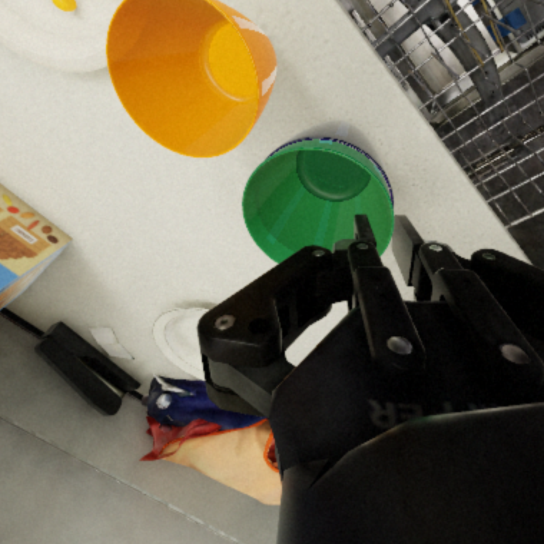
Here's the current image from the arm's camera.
Along the camera's viewing axis, the orange cup near [193, 110] is 18.3 cm out.
Looking at pixel [447, 226] and pixel [397, 471], what sits nearer the lens is pixel [397, 471].
From where the picture was taken, pixel [46, 494] is about 55.1 cm away.
From the lens, pixel [169, 523] is about 63.6 cm away.
The range from the camera to pixel [527, 90] is 72.5 cm.
Pixel [59, 304] lies at roughly 49.7 cm from the camera.
Pixel [78, 402] sits 58.9 cm from the camera.
